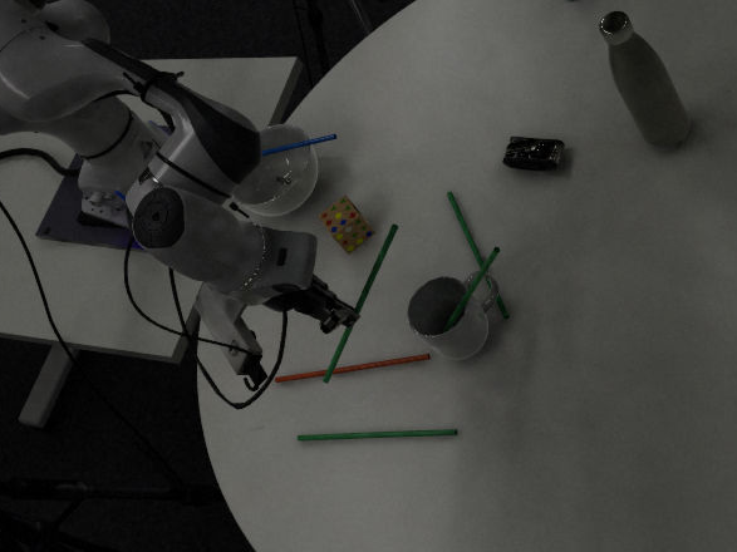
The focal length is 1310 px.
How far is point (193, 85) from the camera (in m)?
2.401
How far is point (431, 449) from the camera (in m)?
1.753
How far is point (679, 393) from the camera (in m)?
1.636
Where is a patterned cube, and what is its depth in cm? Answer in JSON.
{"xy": [355, 225], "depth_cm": 197.5}
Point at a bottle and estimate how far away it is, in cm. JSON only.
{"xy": [659, 113], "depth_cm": 177.5}
